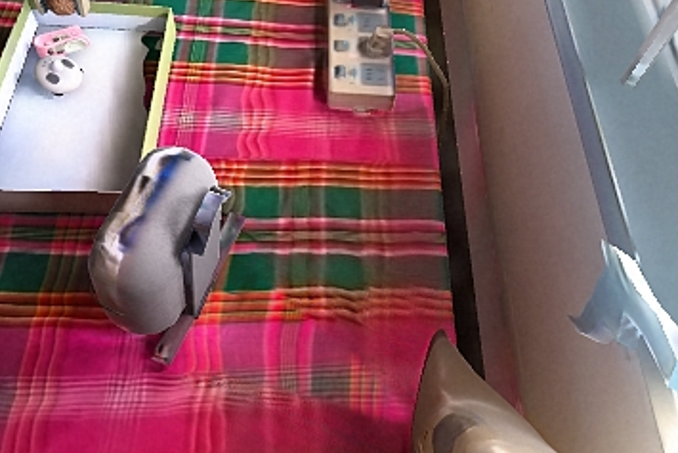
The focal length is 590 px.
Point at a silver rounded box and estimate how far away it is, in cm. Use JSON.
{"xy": [161, 213], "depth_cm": 41.2}
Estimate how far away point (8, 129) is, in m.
0.588
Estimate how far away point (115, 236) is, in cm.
39.6
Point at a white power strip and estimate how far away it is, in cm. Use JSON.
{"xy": [348, 83], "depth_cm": 65.2}
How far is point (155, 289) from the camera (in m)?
0.412
